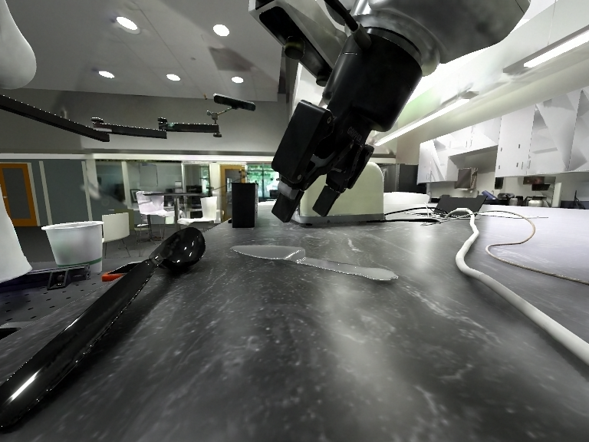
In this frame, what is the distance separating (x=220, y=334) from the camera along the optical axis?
127mm

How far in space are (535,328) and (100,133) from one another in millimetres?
1134

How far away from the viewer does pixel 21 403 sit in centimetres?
8.2

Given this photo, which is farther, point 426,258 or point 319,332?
point 426,258

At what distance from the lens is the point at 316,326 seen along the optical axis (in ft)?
0.441

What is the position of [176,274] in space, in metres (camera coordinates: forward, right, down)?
(0.223, -0.126, 0.057)

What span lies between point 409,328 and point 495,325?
0.056 metres

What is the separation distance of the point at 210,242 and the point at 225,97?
0.717 m

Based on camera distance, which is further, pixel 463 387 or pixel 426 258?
pixel 426 258

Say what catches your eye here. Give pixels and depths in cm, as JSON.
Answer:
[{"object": "thick white cable", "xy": [517, 301], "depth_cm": 14.1}, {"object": "cake server", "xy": [389, 275], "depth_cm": 20.1}, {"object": "black spoon", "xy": [185, 241], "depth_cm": 27.5}]

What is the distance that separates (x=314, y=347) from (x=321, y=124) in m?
0.145

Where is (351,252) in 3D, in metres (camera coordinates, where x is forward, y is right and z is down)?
(0.302, 0.083, 0.046)

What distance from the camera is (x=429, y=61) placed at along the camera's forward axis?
166 millimetres

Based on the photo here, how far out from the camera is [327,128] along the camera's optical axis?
160 mm

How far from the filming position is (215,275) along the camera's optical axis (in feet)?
0.723

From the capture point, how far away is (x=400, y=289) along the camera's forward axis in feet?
0.609

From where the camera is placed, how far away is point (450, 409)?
0.271ft

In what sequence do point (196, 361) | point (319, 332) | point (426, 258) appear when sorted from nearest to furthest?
1. point (196, 361)
2. point (319, 332)
3. point (426, 258)
